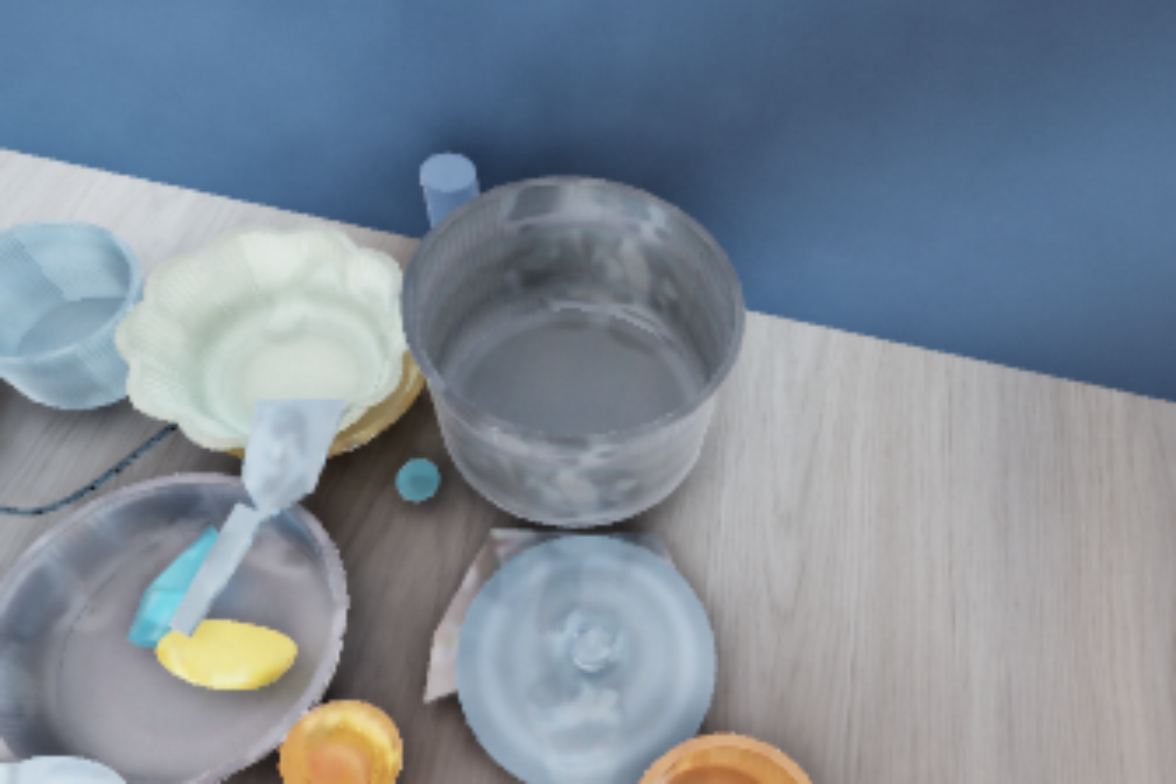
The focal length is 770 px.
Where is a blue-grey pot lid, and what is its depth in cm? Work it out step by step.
Pixel: (561, 677)
Endpoints: (455, 665), (714, 665)
Span in pixels = 714 − 455 = 259 px
True span ≈ 9.4 cm
Distance = focal length × true span ÷ span in pixels = 770 × 9.4 ÷ 259 = 27.9 cm
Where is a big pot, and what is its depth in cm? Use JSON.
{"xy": [642, 309], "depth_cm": 34.7}
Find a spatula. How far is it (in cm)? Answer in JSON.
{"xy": [299, 432], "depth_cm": 26.9}
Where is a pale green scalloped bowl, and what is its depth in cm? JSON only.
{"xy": [229, 327], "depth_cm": 32.0}
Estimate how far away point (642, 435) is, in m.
0.247
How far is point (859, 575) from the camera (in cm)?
31.7
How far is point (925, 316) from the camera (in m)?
0.376
